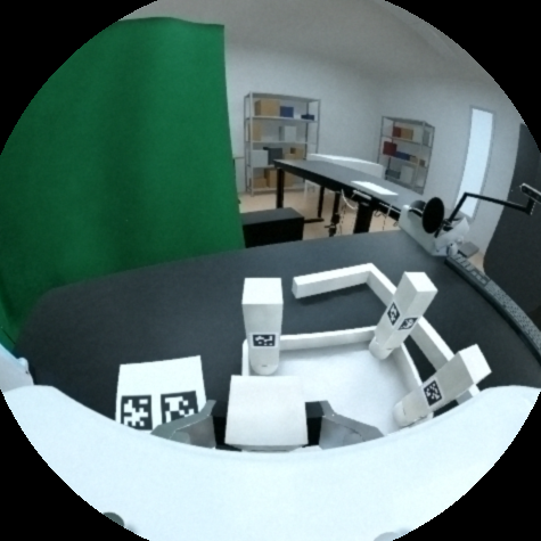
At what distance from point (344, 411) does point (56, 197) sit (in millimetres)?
967

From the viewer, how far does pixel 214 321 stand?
0.293 meters

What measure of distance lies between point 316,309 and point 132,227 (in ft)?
2.244

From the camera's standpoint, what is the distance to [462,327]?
0.256m

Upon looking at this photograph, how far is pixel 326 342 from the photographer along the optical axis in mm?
245

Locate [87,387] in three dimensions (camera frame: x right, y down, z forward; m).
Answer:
(-0.264, 0.167, 0.171)

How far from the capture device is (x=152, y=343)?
9.91 inches

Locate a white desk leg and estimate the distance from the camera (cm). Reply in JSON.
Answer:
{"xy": [440, 386], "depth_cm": 10.8}

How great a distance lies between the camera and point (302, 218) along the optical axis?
1.347 meters

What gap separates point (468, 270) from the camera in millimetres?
370

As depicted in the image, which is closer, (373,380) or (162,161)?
(373,380)

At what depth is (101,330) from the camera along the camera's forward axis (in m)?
0.255

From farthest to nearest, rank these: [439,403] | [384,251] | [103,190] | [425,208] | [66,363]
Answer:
[103,190]
[384,251]
[425,208]
[66,363]
[439,403]

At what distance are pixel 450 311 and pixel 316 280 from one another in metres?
0.300

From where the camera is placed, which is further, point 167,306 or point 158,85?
point 158,85

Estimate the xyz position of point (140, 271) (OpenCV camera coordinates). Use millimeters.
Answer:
(-290, 2, 390)

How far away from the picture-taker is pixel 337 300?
1.087ft

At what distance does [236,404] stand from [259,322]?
93mm
